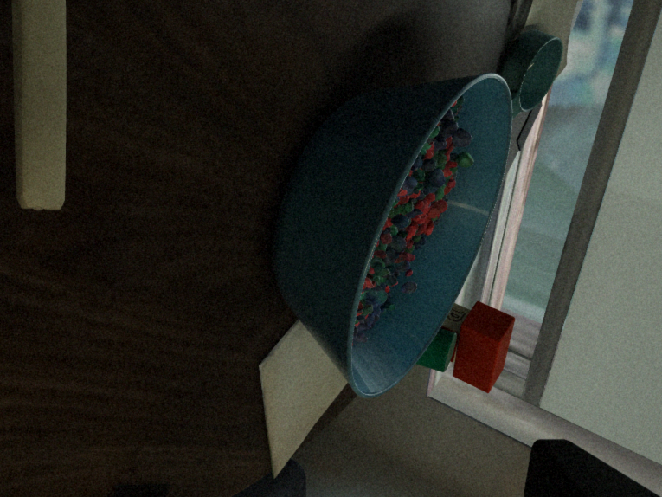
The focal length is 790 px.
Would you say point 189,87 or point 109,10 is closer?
point 109,10

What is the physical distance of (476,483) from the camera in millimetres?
1821

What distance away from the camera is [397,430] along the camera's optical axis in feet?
6.16

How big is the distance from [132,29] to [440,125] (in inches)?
7.71

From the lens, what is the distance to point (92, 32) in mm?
241

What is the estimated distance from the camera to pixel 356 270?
0.33 metres

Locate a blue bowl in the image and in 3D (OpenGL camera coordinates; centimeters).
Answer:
[335,192], at (0.2, 2.5, -35.0)

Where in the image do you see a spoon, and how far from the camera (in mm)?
(33,192), 150 mm

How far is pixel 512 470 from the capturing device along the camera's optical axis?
1722 millimetres

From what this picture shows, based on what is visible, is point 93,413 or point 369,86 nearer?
point 93,413

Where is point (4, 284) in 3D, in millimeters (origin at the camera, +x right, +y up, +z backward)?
(-104, -11, -249)

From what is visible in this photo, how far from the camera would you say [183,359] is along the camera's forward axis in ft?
1.19

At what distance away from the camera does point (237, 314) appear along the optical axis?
393 millimetres

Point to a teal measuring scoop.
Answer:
(531, 85)

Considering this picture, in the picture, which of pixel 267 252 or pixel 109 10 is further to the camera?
pixel 267 252

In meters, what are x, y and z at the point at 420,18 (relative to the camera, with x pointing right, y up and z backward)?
(0.050, 0.130, -0.447)

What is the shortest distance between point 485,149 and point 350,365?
0.17 m

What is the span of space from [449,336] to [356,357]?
132mm

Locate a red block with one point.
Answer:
(478, 338)

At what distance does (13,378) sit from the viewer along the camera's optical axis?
10.59 inches

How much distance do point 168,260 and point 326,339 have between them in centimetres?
8.8
